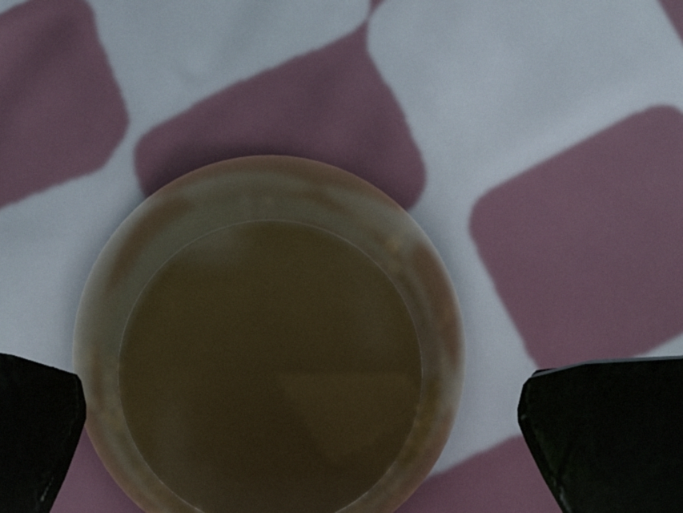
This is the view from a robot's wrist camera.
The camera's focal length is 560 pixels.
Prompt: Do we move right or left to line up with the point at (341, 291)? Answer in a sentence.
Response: Relative to the gripper, the point at (341, 291) is on the right.

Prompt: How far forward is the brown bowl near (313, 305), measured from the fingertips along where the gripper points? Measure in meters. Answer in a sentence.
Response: The axial distance from the jaws to the brown bowl near (313, 305) is 0.017 meters.

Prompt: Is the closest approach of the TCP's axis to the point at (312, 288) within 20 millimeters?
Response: yes

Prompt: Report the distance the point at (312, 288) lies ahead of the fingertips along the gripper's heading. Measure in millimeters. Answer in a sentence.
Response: In the gripper's forward direction, the gap from the tips to the point at (312, 288) measures 19 millimeters.

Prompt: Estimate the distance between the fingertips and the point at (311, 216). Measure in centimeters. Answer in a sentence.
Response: The distance from the fingertips to the point at (311, 216) is 3.6 centimeters.

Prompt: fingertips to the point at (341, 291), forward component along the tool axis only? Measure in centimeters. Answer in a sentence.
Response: The along-axis distance from the fingertips to the point at (341, 291) works out to 1.9 centimeters.

